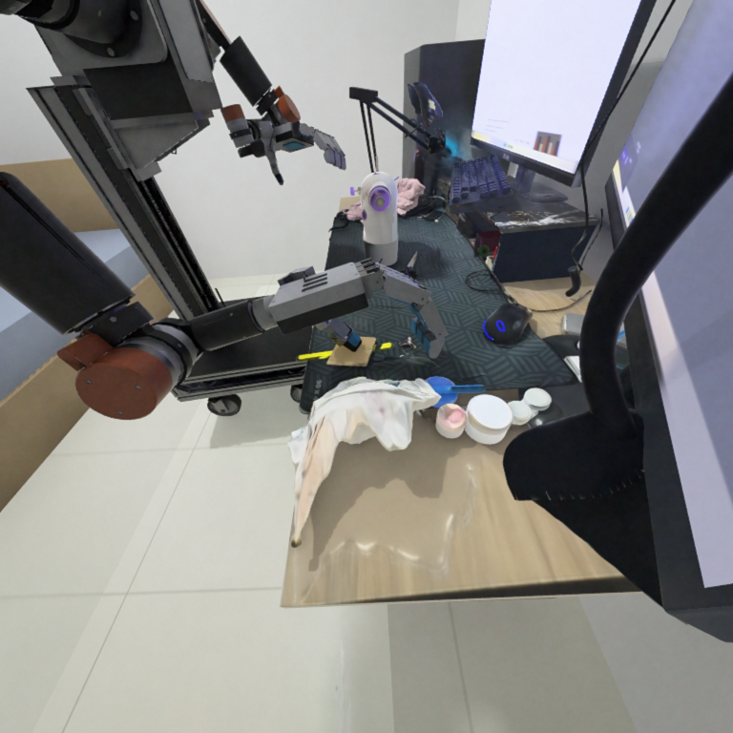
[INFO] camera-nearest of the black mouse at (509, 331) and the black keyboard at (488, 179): the black mouse
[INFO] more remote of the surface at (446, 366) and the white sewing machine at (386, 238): the white sewing machine at (386, 238)
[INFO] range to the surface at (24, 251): 23.4 cm
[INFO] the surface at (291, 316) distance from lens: 32.3 cm
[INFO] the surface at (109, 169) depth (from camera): 72.0 cm
